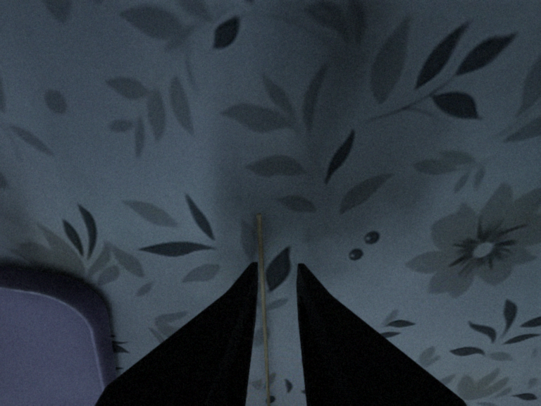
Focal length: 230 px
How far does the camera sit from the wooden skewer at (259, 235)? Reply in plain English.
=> The image puts the wooden skewer at (259, 235) at a depth of 12.9 cm.
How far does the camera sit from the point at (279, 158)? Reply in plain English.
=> The image puts the point at (279, 158) at a depth of 11.3 cm.
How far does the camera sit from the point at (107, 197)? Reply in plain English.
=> The image puts the point at (107, 197) at a depth of 12.3 cm.
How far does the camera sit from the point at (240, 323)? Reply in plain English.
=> The image puts the point at (240, 323) at a depth of 6.7 cm.
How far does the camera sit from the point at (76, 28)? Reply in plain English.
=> The image puts the point at (76, 28) at a depth of 9.1 cm.
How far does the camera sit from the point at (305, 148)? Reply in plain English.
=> The image puts the point at (305, 148) at a depth of 11.1 cm.
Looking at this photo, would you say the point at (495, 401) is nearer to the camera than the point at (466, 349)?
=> Nope.
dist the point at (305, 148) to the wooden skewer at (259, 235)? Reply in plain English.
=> The point at (305, 148) and the wooden skewer at (259, 235) sit about 5.3 cm from each other.
